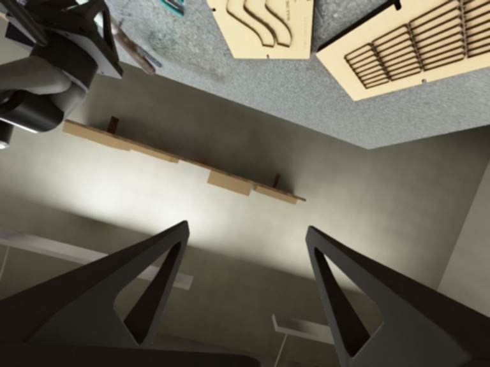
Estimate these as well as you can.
approach-axis distance from the fingertips to the spot at (30, 110) ... 12 centimeters.
approach-axis distance from the fingertips to the spot at (84, 16) ... 18 centimeters.
approach-axis distance from the fingertips to the spot at (30, 113) ... 12 centimeters.
